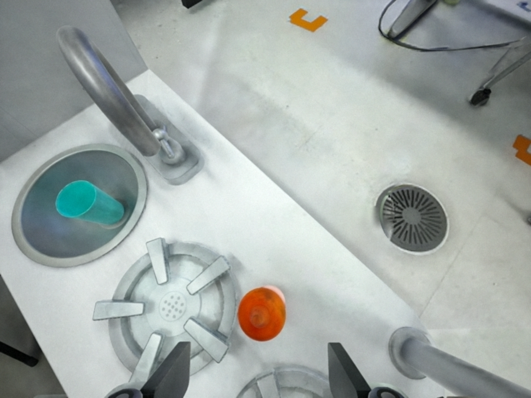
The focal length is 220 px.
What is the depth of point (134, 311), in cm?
21.7
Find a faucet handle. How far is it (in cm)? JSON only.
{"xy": [172, 147], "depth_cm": 25.6}
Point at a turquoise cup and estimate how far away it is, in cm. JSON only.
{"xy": [96, 202], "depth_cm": 27.8}
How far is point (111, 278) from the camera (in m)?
0.251
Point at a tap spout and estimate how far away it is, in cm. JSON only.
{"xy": [92, 78], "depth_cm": 14.5}
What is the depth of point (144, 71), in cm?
35.6
